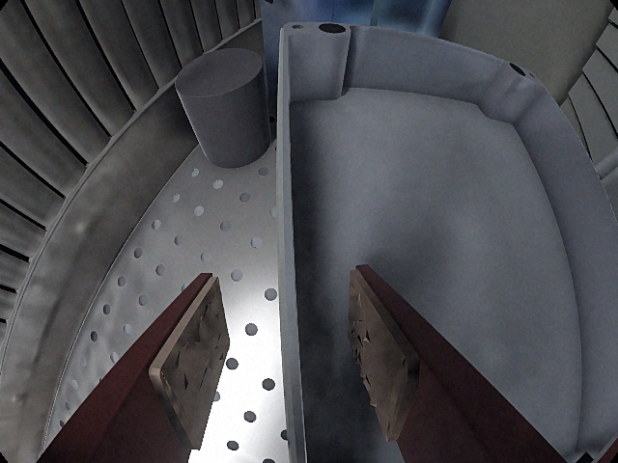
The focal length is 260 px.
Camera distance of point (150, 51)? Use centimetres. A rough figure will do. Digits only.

15

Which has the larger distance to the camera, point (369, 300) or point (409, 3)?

point (409, 3)

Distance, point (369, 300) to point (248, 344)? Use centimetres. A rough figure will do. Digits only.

18

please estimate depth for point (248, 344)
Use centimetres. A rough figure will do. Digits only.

20

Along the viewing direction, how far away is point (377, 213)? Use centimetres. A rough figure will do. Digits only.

10

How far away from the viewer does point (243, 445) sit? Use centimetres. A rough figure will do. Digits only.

17

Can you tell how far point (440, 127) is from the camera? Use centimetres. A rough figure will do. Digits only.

12

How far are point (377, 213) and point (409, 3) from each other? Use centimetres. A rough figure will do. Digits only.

17

